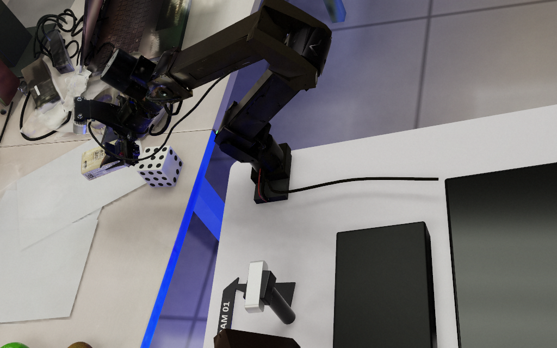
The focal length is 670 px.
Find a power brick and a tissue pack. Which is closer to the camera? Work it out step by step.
Power brick: pixel (43, 90), depth: about 160.6 cm
Tissue pack: pixel (87, 163), depth: about 121.0 cm
Compare the depths: 121.0 < 160.6
Closer to the camera: tissue pack
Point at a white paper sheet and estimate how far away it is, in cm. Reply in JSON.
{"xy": [28, 287], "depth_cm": 128.9}
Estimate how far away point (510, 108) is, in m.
2.062
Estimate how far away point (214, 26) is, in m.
1.578
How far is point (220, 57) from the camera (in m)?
0.961
